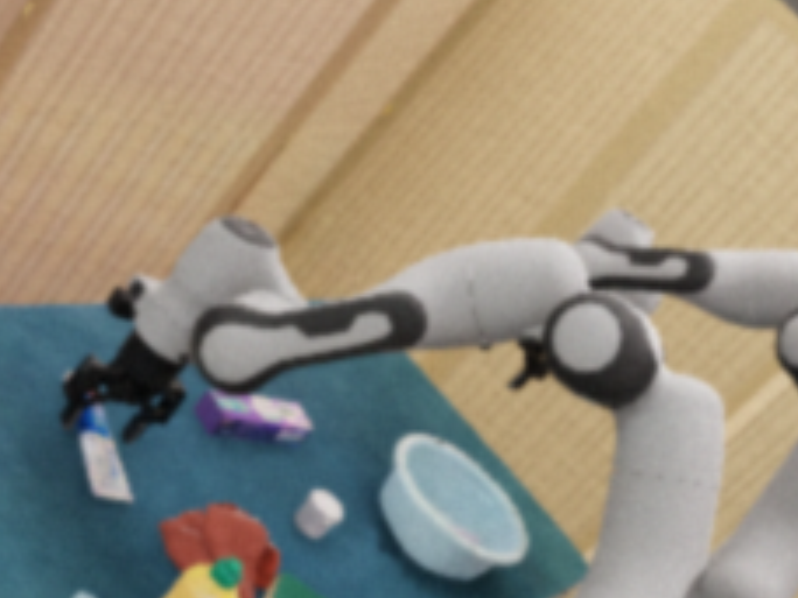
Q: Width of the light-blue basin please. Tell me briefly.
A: Somewhere near 0.7 feet.
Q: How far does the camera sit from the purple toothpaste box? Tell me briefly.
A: Maybe 6.1 feet.
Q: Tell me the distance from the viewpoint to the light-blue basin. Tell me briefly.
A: 6.1 feet from the camera.
